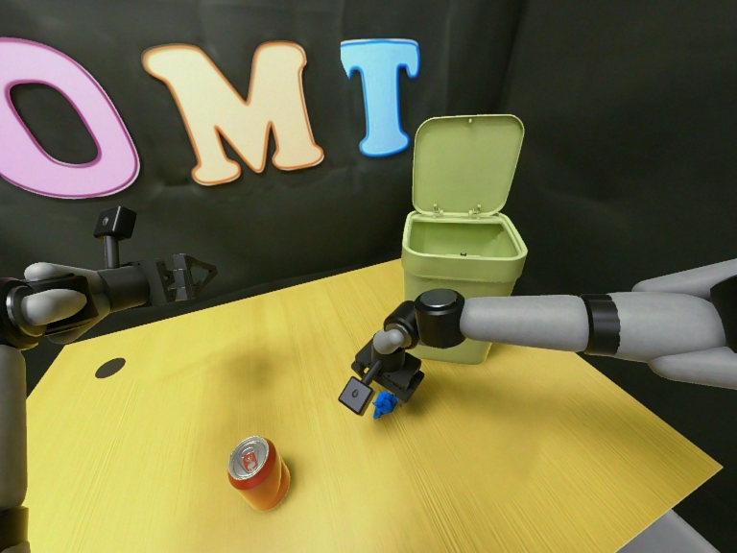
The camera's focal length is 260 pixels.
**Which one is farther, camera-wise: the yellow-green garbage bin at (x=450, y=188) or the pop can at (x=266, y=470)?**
the yellow-green garbage bin

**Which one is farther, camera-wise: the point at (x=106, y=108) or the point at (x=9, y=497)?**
the point at (x=106, y=108)

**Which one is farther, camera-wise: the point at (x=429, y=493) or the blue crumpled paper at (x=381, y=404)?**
the blue crumpled paper at (x=381, y=404)

